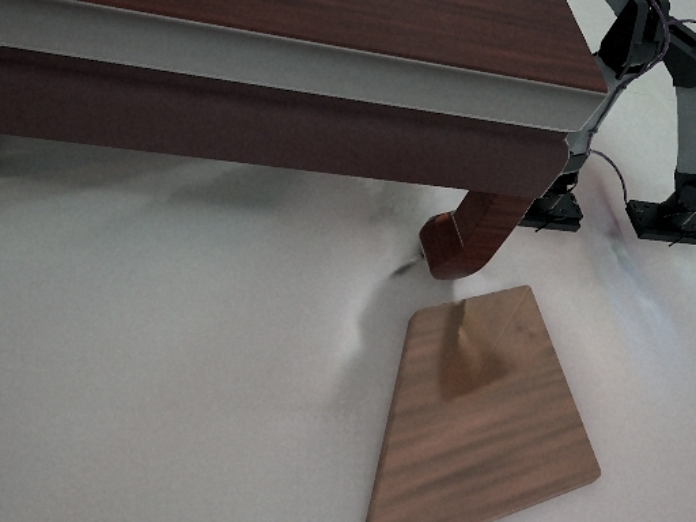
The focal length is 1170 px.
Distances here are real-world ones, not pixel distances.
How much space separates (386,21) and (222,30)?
10.48 inches

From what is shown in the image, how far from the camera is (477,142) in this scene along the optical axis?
1.798 meters

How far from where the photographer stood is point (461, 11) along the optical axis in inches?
68.89

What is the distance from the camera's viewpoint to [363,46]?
1.594 m

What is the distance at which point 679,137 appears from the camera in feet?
7.575

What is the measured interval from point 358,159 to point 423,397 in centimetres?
40.8

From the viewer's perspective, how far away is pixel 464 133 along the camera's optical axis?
178.3 cm

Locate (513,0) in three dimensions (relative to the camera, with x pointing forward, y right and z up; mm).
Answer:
(1831, 259, 408)

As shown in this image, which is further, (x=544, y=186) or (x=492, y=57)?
(x=544, y=186)

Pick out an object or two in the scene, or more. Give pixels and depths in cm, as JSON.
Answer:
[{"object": "brown board", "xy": [466, 403], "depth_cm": 191.8}]

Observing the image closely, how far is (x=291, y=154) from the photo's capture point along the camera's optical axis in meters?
1.713

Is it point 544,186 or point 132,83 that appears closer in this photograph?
point 132,83

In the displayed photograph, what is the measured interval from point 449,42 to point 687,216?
935mm

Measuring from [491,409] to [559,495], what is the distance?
0.576 ft

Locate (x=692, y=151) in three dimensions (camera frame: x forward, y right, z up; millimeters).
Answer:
(2311, 682, 216)

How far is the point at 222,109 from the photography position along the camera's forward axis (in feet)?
5.287

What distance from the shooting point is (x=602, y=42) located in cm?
205.0
